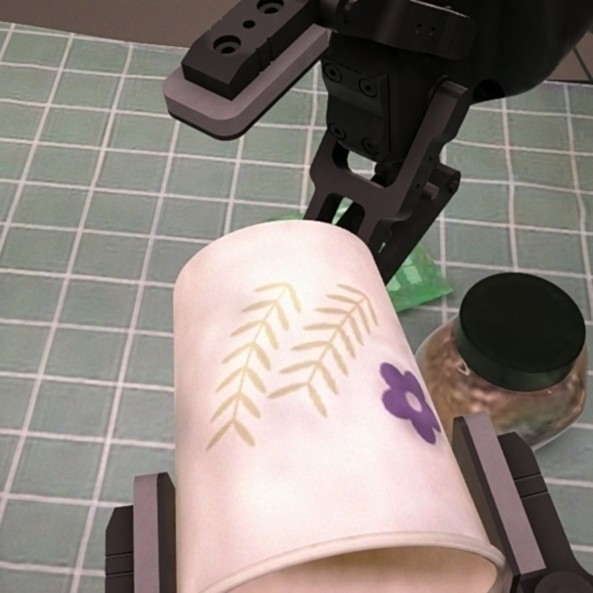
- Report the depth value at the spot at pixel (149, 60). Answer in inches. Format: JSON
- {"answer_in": 30}
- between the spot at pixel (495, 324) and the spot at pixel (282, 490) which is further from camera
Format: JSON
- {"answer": "spot at pixel (495, 324)"}
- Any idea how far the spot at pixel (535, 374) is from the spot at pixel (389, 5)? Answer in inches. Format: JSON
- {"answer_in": 11}
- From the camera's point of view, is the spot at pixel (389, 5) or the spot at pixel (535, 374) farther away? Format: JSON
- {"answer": "spot at pixel (535, 374)"}
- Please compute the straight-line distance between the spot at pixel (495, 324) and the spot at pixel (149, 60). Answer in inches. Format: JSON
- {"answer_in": 15}
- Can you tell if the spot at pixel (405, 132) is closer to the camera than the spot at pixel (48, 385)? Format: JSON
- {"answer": true}
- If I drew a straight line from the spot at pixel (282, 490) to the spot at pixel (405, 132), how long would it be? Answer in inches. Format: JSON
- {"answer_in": 6}
